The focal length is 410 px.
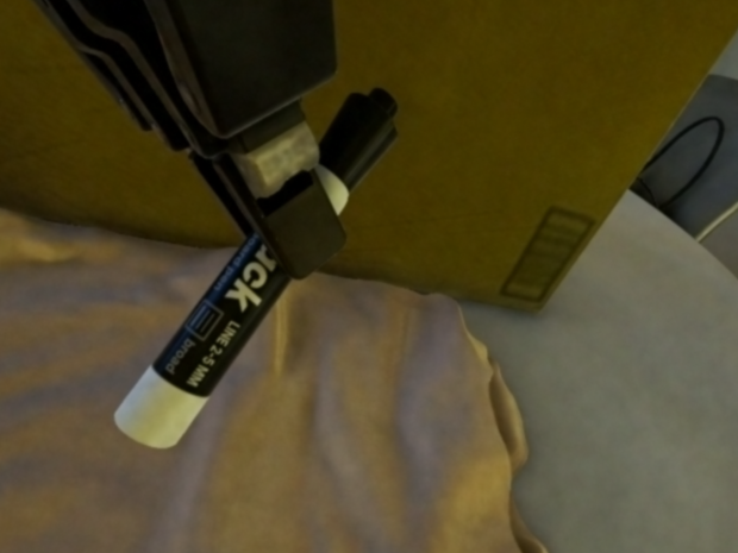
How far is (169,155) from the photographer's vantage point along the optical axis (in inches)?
10.20

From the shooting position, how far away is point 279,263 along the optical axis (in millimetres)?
118

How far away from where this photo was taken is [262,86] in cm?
7.5

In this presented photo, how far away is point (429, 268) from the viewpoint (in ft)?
1.015

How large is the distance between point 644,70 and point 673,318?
283mm

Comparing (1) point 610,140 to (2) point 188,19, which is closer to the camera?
(2) point 188,19

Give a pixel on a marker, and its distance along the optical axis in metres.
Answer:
[198,357], 0.113 metres

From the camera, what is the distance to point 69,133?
9.79 inches

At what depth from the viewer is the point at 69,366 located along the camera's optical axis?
0.190 metres

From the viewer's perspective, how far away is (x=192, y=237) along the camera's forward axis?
0.289 meters

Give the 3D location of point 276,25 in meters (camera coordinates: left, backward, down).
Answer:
(0.014, -0.071, -0.038)

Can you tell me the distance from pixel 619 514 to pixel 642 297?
29.8cm

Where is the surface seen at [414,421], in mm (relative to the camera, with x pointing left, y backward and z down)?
(-23, -197, 74)

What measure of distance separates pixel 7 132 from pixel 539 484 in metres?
0.342

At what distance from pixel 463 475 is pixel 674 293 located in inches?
17.19

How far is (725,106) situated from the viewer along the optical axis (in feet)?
3.051

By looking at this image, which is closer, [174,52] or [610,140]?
[174,52]

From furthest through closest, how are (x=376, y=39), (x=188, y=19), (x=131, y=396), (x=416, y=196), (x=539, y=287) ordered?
1. (x=539, y=287)
2. (x=416, y=196)
3. (x=376, y=39)
4. (x=131, y=396)
5. (x=188, y=19)
